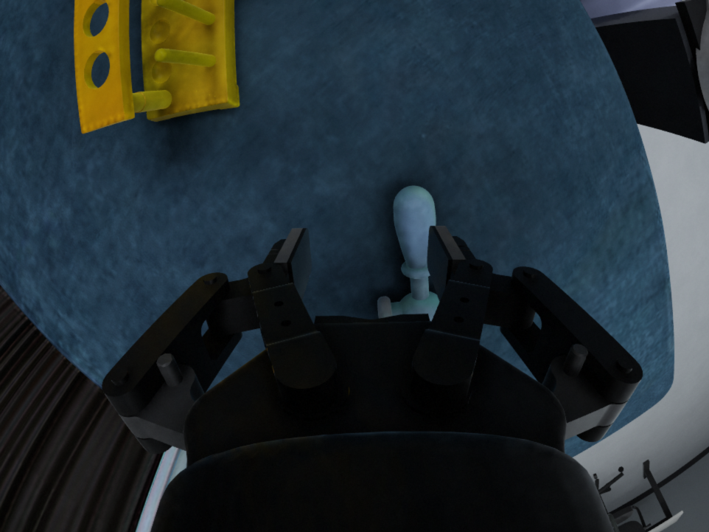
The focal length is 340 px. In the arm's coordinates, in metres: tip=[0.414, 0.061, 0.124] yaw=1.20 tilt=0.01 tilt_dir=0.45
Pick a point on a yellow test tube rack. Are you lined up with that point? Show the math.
Yellow test tube rack: at (186, 39)
Going straight down, the gripper lands at: (366, 185)
Offset right in the picture ≈ -0.126 m
Offset up in the picture ≈ 0.125 m
Picture right, in the arm's axes = (cos(yaw), sin(yaw)) = (cos(1.20), sin(1.20)) = (0.362, 0.932)
Picture up, in the arm's axes = (-sin(yaw), cos(yaw)) = (-0.932, 0.362)
Move = offset right × picture right + offset up × picture up = -0.126 × (0.362, 0.932) + 0.125 × (-0.932, 0.362) = (-0.162, -0.072) m
New position = tip + move = (0.414, 0.061) + (-0.162, -0.072) = (0.252, -0.011) m
Length of the move = √((-0.162)² + (-0.072)²) = 0.177 m
Lined up (within 0.02 m)? 0.177 ≥ 0.02, so no
